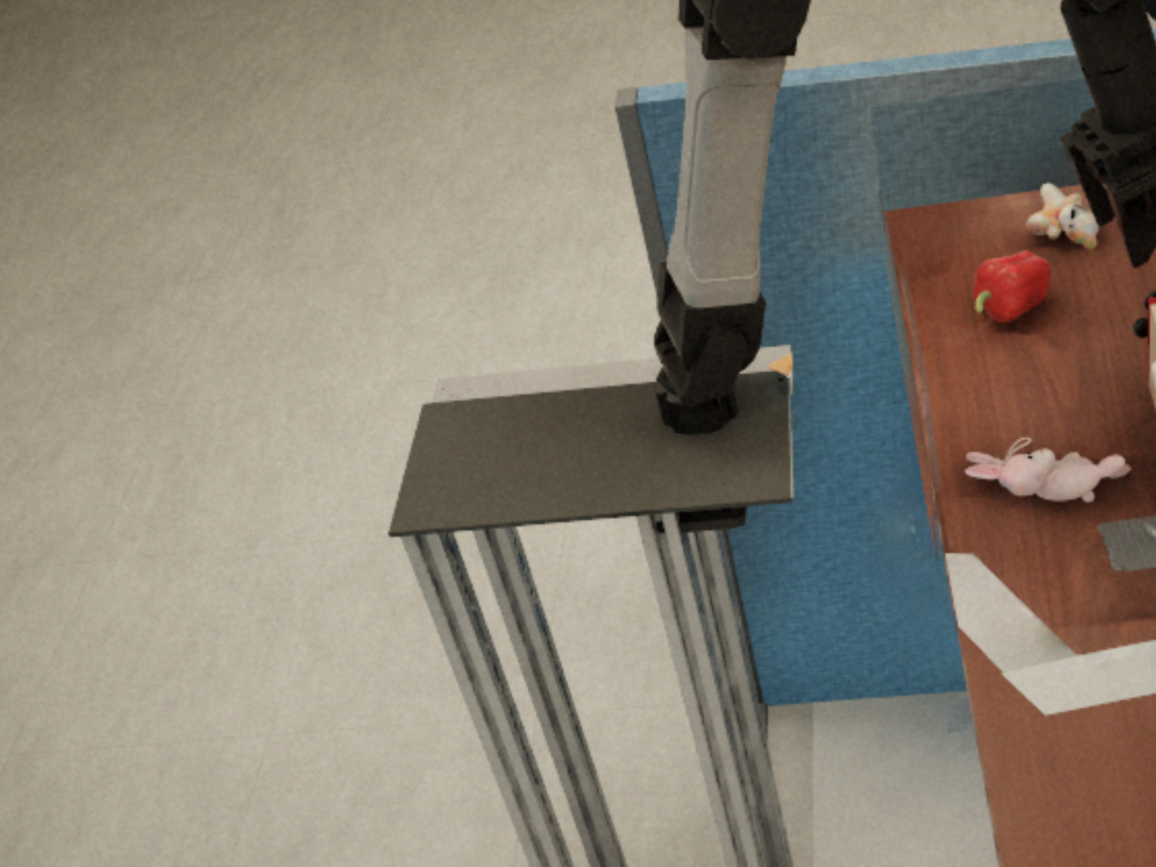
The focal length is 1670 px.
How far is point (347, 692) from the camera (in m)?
2.176
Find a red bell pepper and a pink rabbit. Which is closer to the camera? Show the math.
Red bell pepper: at (1018, 294), depth ≈ 135.2 cm
Pink rabbit: at (1060, 486), depth ≈ 119.7 cm
Compare the depths: 119.7 < 135.2
Answer: pink rabbit
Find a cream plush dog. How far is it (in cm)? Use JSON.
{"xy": [1060, 207], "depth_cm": 144.9}
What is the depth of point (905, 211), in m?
1.521
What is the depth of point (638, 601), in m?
2.231
